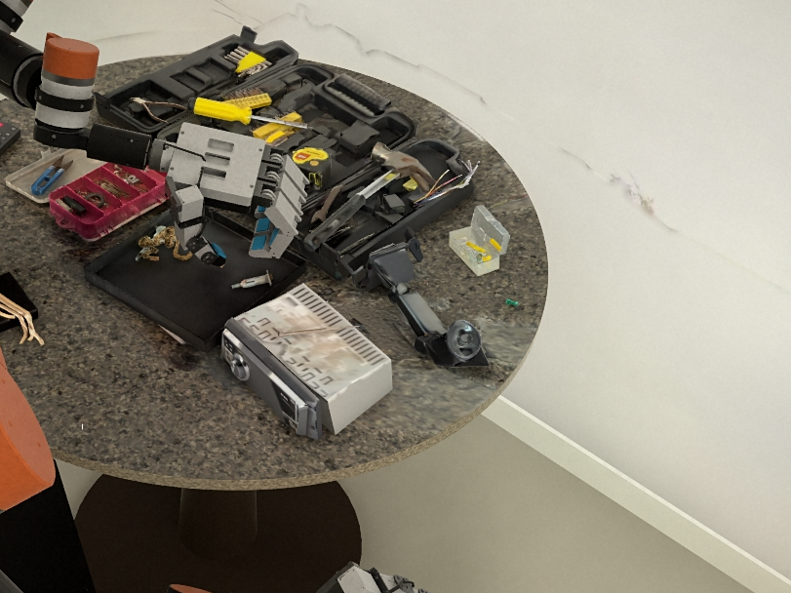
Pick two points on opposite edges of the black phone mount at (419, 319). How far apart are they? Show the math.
Physical size ≈ 19.2 cm
Edge pixels: (375, 250), (451, 367)
Size in the image = sqrt((451 - 375)^2 + (367 - 250)^2) = 140 px
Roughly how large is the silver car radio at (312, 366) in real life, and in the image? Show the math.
Physical size ≈ 20.4 cm
Edge pixels: (252, 308), (361, 414)
Size in the image = sqrt((361 - 252)^2 + (414 - 308)^2) = 152 px
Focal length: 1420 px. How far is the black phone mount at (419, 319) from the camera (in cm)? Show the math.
Depth = focal length * physical size / size in the image = 1420 * 19.2 / 140 = 194.7 cm
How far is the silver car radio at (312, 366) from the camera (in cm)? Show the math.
Depth = focal length * physical size / size in the image = 1420 * 20.4 / 152 = 190.6 cm
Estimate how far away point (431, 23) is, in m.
2.485
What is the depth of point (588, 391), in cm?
264.4
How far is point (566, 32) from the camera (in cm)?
229.6
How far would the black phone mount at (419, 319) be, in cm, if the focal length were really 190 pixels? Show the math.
Depth = focal length * physical size / size in the image = 190 * 19.2 / 140 = 26.1 cm
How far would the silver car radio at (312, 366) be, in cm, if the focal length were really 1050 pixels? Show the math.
Depth = focal length * physical size / size in the image = 1050 * 20.4 / 152 = 140.9 cm
